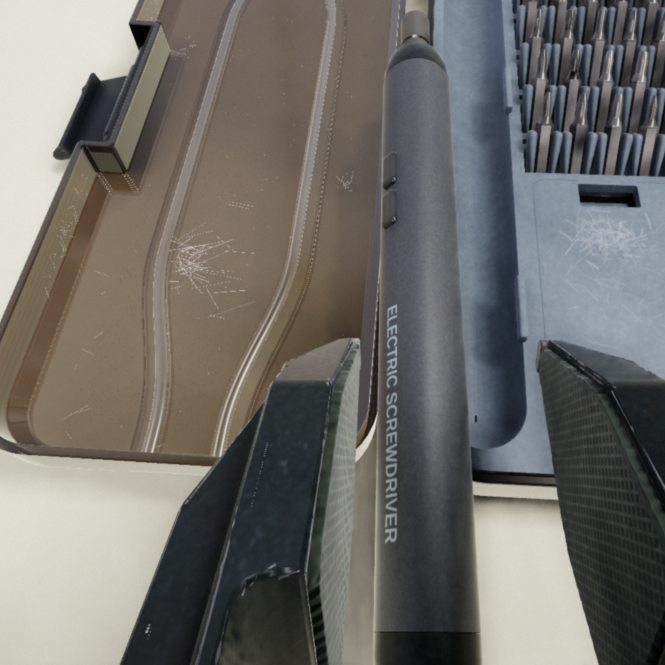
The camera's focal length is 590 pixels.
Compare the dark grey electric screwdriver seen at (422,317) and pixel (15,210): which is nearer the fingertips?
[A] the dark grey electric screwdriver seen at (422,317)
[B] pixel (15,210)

[A]

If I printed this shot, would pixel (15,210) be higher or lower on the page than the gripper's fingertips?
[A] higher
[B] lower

[A]

